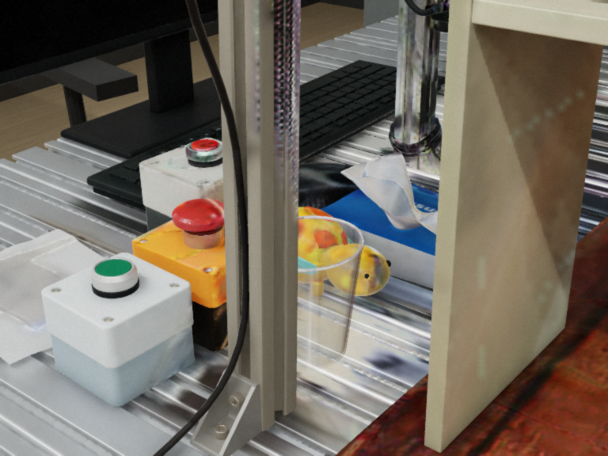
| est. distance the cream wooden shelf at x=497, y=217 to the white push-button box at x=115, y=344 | 24.3 cm. |
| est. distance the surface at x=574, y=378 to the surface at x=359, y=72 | 61.4 cm. |
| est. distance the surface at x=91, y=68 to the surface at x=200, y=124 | 47.9 cm. |
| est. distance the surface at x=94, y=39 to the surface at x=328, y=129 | 25.3 cm. |
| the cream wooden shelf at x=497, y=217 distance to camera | 51.2 cm. |
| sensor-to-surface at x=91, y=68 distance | 142.5 cm. |
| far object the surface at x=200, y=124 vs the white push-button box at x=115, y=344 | The surface at x=200, y=124. |
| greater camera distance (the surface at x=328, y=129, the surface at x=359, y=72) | The surface at x=359, y=72. |
